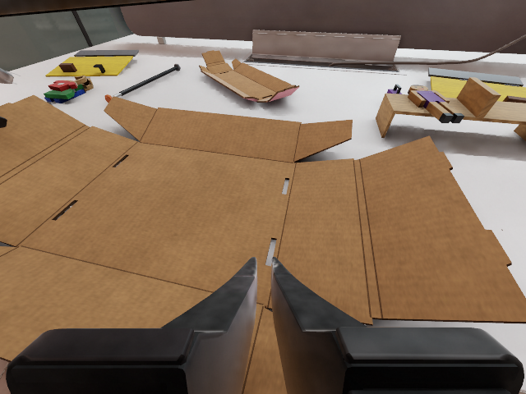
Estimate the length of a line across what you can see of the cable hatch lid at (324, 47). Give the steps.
Real size ~ 37.1 cm
Opposite edges: (252, 44), (396, 50)
Size in the image = sqrt((396 - 252)**2 + (50 - 44)**2) = 144 px
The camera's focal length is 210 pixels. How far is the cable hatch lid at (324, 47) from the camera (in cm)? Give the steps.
Distance = focal length * real size / size in the image = 210 * 37.1 / 144 = 54.1 cm
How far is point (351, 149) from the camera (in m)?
0.274
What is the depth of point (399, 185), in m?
0.174
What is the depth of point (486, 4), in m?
0.472
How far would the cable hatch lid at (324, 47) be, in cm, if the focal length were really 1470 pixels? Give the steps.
Distance = focal length * real size / size in the image = 1470 * 37.1 / 144 = 378.7 cm
